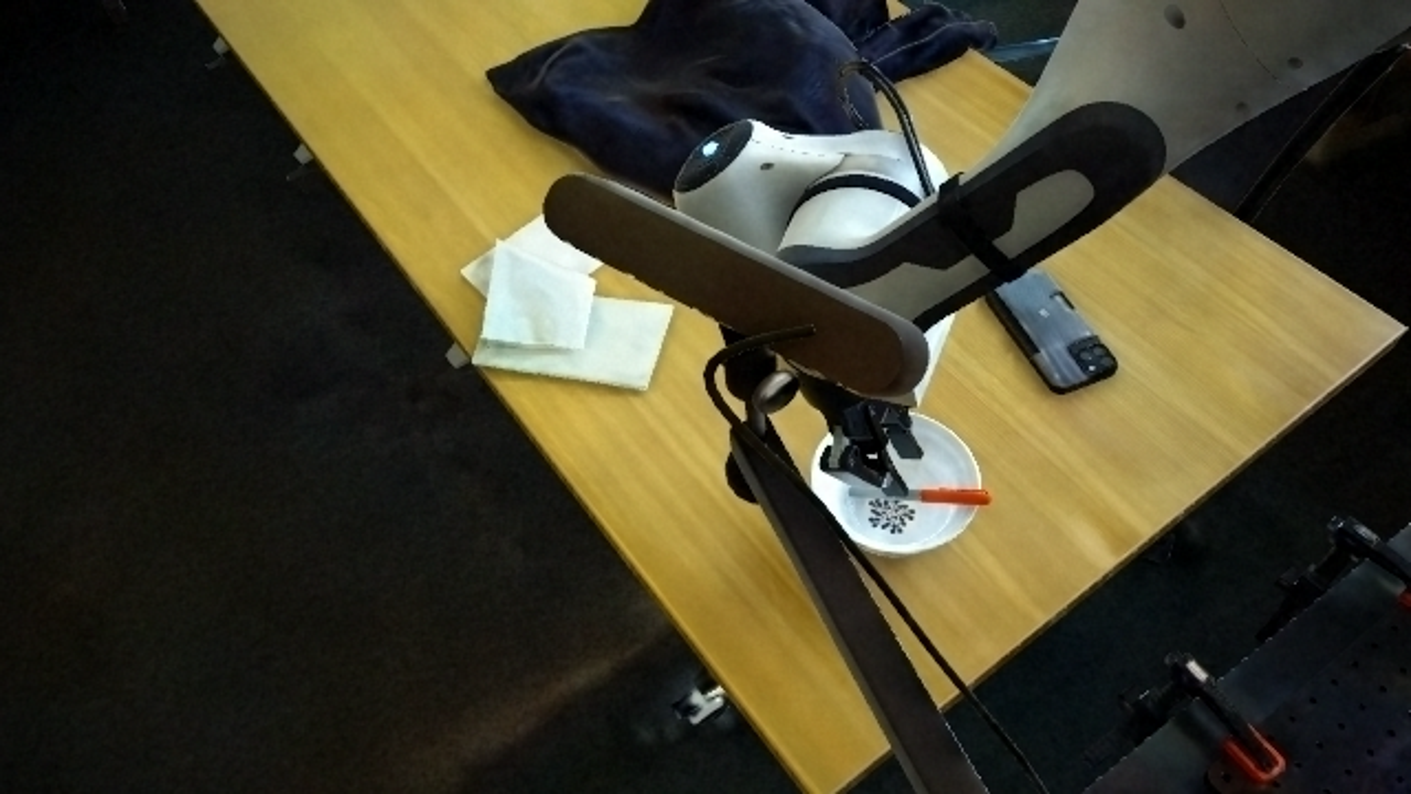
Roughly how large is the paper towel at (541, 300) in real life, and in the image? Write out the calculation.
Real size ≈ 10.9 cm
Opposite edges: (489, 292), (590, 309)
Size in pixels = √((590 − 489)² + (309 − 292)²) = 102 px
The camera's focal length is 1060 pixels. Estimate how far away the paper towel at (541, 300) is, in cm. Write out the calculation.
Distance = focal length × real size / size in pixels = 1060 × 10.9 / 102 = 113.3 cm
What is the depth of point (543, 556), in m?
1.820
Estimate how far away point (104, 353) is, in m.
2.187
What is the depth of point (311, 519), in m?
1.906
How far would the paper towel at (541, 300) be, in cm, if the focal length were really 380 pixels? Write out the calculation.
Distance = focal length × real size / size in pixels = 380 × 10.9 / 102 = 40.6 cm
